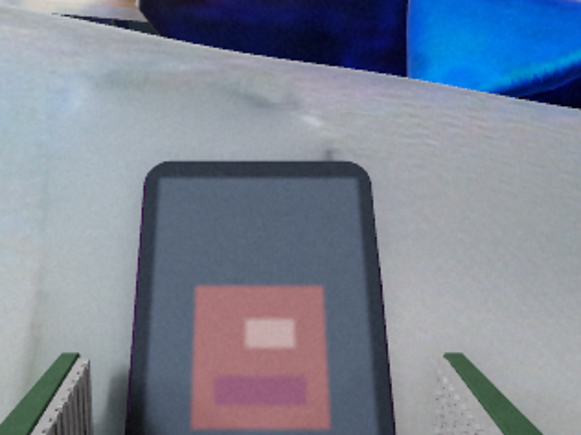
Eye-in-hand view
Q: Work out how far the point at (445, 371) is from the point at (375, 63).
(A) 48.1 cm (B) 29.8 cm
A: B
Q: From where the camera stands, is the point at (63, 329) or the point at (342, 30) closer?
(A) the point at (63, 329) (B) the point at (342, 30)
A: A
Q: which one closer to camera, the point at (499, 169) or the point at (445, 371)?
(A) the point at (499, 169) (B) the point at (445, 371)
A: B
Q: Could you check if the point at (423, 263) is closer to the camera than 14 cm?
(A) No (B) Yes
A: A
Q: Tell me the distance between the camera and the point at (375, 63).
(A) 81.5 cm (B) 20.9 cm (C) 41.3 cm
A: C
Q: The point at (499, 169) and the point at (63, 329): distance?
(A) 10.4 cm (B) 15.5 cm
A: B
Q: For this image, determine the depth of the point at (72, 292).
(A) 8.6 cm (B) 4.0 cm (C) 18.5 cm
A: C
